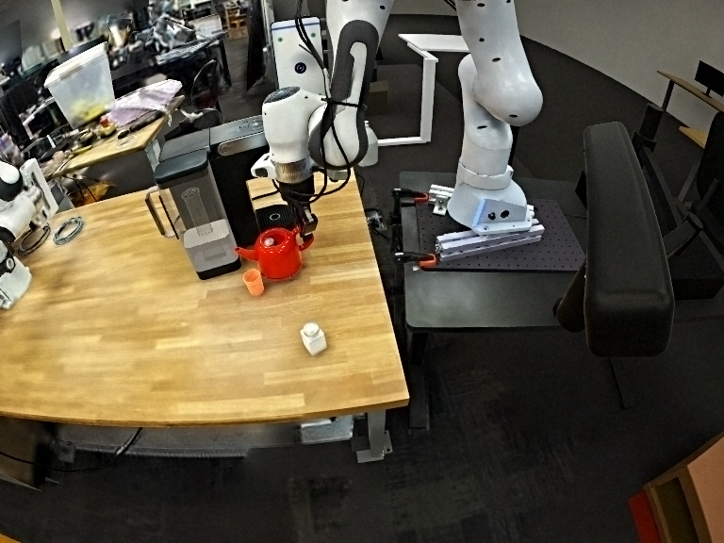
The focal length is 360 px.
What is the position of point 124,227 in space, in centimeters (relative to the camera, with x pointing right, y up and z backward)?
(-80.4, 14.9, -102.5)

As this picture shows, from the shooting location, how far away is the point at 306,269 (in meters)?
0.859

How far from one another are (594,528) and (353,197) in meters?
1.507

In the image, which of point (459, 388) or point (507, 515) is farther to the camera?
point (459, 388)

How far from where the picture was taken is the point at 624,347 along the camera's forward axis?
0.094 metres

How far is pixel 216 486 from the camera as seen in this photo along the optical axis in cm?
111.5

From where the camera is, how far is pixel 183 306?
30.99 inches

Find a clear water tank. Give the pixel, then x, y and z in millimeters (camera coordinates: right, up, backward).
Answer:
(206,247), at (-361, 56, -780)

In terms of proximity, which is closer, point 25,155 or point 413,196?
point 413,196

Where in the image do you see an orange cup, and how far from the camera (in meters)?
[251,280], 0.808 meters

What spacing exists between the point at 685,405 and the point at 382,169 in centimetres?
246.6

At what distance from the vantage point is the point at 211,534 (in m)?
0.980

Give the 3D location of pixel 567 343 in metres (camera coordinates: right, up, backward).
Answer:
(0.983, -0.344, -1.493)

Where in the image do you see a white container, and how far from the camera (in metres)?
(314,335), 0.654 metres

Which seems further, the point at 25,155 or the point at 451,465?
the point at 25,155

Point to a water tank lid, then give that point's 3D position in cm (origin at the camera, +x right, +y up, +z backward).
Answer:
[185,166], at (-35.7, 21.2, -64.3)

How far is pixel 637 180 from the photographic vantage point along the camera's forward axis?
125 millimetres

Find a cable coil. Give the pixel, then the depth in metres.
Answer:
(57, 233), 1.018 metres

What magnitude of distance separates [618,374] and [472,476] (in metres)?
0.815

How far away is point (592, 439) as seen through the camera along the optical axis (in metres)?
1.159

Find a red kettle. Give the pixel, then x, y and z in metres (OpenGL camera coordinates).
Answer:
(281, 255), at (-0.178, 0.034, -0.778)

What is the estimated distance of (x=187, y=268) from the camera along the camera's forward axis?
878mm

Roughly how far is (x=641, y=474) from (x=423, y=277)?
4.399ft
